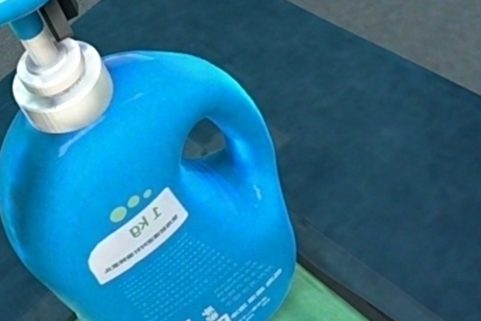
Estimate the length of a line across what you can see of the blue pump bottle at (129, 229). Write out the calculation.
Real span: about 12.8 cm
Edges: (54, 292), (263, 119)
Apparent span = sqrt((263 - 54)^2 + (292 - 119)^2) = 271 px
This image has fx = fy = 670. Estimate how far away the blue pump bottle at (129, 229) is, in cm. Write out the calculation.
Depth = focal length * real span / apparent span = 670 * 12.8 / 271 = 31.6 cm
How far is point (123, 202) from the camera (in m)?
0.267
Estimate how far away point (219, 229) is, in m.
0.325
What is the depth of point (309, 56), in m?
0.620
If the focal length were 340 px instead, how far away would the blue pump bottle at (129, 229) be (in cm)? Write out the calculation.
Depth = focal length * real span / apparent span = 340 * 12.8 / 271 = 16.1 cm
